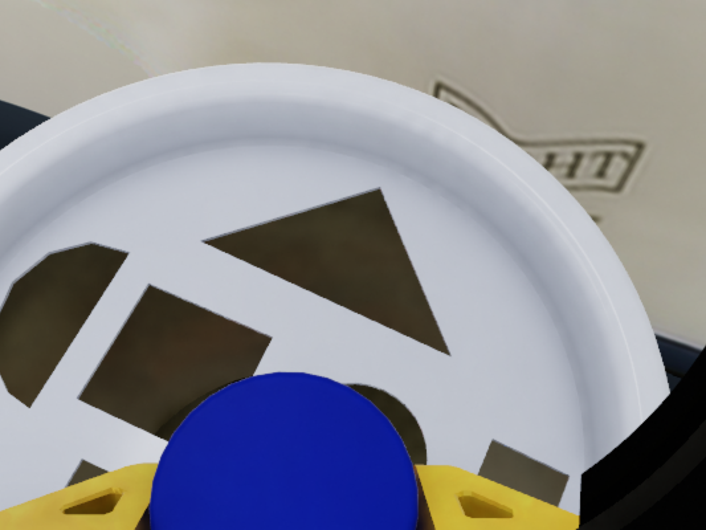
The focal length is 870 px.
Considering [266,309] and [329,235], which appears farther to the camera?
[329,235]

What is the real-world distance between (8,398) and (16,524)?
121 mm

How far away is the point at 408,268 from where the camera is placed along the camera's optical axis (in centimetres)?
29.0

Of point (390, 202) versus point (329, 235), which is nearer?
point (390, 202)

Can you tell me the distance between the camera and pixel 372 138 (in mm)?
223

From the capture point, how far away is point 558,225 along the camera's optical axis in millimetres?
201

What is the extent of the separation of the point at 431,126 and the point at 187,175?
65 mm

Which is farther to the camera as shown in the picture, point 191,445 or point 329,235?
point 329,235

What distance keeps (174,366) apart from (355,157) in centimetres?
16.8

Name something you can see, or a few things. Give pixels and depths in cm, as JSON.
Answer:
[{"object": "white bucket lid", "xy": [514, 272], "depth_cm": 21.4}]

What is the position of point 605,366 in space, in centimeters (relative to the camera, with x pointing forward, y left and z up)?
(19.1, -5.5, -2.2)

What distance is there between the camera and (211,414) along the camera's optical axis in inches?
3.72

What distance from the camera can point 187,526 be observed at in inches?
3.50

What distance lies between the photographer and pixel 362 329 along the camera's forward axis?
0.21 m

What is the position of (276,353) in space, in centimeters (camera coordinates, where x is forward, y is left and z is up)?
(20.4, 1.8, -2.1)

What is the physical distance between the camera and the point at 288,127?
0.742 feet

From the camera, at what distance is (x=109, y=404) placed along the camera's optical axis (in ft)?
1.10

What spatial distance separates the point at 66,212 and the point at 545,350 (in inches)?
4.89
